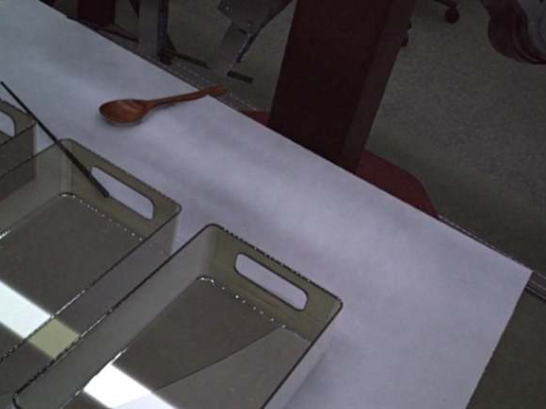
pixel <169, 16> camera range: 2.377m
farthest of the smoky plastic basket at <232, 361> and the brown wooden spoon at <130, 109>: The brown wooden spoon
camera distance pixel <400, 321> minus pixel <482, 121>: -1.563m
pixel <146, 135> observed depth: 0.937m
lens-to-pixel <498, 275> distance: 0.871m
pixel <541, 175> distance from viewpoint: 2.214m
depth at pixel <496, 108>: 2.434m
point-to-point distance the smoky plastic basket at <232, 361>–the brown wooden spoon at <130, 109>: 0.390m
